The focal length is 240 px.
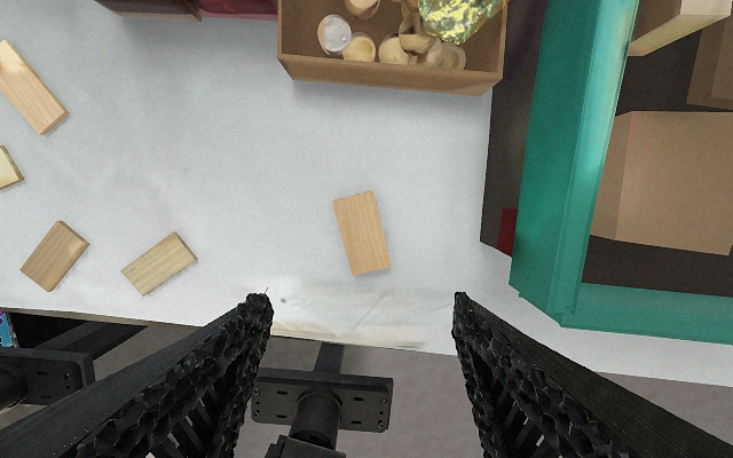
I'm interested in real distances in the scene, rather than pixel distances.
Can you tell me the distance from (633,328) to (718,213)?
0.262 ft

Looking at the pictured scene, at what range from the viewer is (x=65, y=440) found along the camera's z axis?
37mm

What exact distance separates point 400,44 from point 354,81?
62 millimetres

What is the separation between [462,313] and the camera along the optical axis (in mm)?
91

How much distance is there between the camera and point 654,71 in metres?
0.161

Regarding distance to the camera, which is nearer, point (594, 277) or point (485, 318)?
point (485, 318)

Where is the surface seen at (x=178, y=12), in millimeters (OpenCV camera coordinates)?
(-207, -238, 263)

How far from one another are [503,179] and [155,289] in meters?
0.482

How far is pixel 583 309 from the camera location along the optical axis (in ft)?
0.459

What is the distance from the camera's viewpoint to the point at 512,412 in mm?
67

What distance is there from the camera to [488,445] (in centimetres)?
7.3

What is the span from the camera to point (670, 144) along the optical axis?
0.131 metres

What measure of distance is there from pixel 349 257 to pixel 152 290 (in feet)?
0.946

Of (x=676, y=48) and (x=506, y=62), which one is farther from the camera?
(x=506, y=62)

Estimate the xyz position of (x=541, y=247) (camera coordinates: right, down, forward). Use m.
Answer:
(0.110, 0.012, 0.150)

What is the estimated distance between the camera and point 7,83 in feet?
0.960

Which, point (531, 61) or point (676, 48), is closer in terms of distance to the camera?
point (676, 48)
